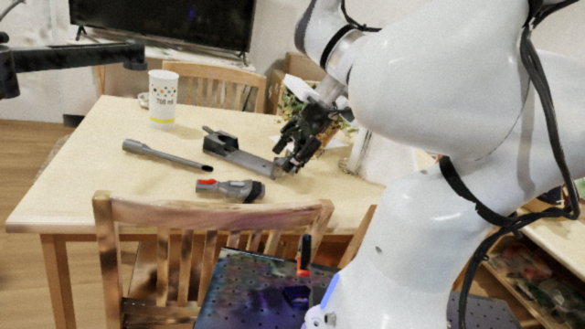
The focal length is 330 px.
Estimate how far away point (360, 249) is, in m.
0.409
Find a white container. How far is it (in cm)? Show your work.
Pixel: (158, 83)
Opposite edges: (163, 70), (163, 129)
Apparent span = 129 - 70 = 59 px
Actual span ≈ 19.1 cm
Distance from the camera = focal length * actual span / apparent span = 330 * 19.1 / 59 = 106.8 cm
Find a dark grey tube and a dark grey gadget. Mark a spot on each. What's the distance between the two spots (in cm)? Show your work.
Dark grey tube: pixel (128, 145), depth ≈ 90.5 cm
Dark grey gadget: pixel (221, 143), depth ≈ 97.8 cm
Difference across the image ≈ 23.8 cm
Depth difference = 97.8 - 90.5 = 7.3 cm
Total distance = sqrt(difference across the image^2 + depth difference^2) = sqrt(23.8^2 + 7.3^2) = 24.9 cm
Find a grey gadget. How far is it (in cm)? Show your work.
Pixel: (245, 194)
Opposite edges: (195, 191), (264, 191)
Apparent span = 264 - 195 = 69 px
Actual span ≈ 16.8 cm
Distance from the camera = focal length * actual span / apparent span = 330 * 16.8 / 69 = 80.3 cm
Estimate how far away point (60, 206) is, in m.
0.684
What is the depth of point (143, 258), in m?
0.986
